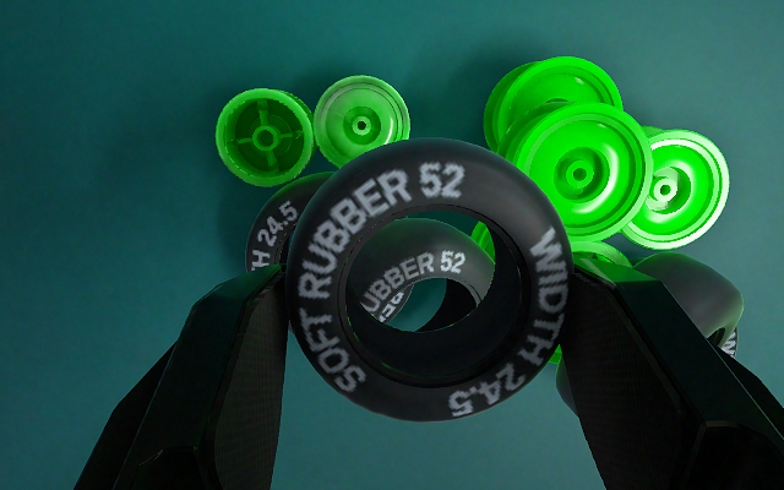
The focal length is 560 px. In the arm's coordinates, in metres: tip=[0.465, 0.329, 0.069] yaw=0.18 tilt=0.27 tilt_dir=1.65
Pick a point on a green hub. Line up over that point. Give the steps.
Green hub: at (262, 128)
Spot straight below the gripper: (410, 241)
Gap right in the picture ≈ -0.038 m
Gap up in the picture ≈ 0.026 m
Picture right, in the arm's axes = (cos(yaw), sin(yaw)) = (cos(0.18), sin(0.18)) = (0.984, 0.179)
Picture up, in the arm's axes = (-sin(yaw), cos(yaw)) = (-0.179, 0.984)
Move = gap right × picture right + gap up × picture up = -0.038 × (0.984, 0.179) + 0.026 × (-0.179, 0.984) = (-0.042, 0.019) m
New position = tip + move = (0.465, 0.329) + (-0.042, 0.019) = (0.423, 0.348) m
Length of the move = √((-0.042)² + 0.019²) = 0.046 m
Lined up before moving (within 0.02 m)? 0.046 ≥ 0.02, so no
